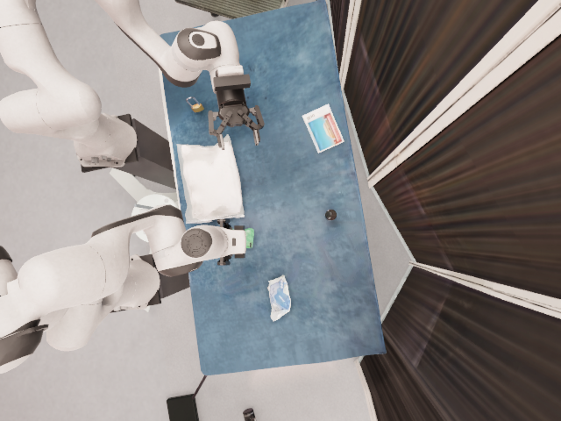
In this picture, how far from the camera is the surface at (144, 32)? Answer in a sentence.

The surface at (144, 32) appears at a camera distance of 38.2 inches.

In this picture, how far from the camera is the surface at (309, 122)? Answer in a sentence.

The surface at (309, 122) appears at a camera distance of 49.5 inches.

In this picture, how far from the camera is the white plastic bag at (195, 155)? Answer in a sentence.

The white plastic bag at (195, 155) appears at a camera distance of 48.9 inches.

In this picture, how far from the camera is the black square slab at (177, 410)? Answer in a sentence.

The black square slab at (177, 410) appears at a camera distance of 75.6 inches.

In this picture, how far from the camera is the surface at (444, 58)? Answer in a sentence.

The surface at (444, 58) appears at a camera distance of 30.3 inches.

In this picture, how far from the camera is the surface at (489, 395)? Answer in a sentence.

The surface at (489, 395) appears at a camera distance of 32.1 inches.

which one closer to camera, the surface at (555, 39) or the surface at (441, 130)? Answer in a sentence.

Of the surface at (555, 39) and the surface at (441, 130), the camera is closer to the surface at (555, 39).

